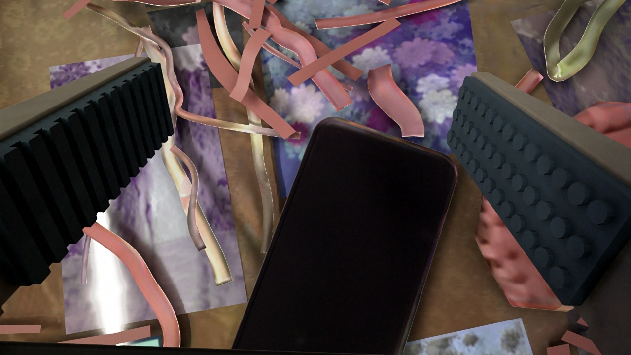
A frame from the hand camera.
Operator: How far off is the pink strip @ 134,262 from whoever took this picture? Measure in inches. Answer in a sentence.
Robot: I'd estimate 7.2 inches.
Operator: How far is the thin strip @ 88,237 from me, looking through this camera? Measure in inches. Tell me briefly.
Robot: About 7.2 inches.
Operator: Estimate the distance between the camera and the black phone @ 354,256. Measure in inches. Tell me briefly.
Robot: Estimated at 6.7 inches.
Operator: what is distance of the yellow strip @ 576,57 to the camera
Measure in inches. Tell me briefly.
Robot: 7.3 inches from the camera.
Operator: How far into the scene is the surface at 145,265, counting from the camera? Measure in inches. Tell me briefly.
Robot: Estimated at 7.2 inches.
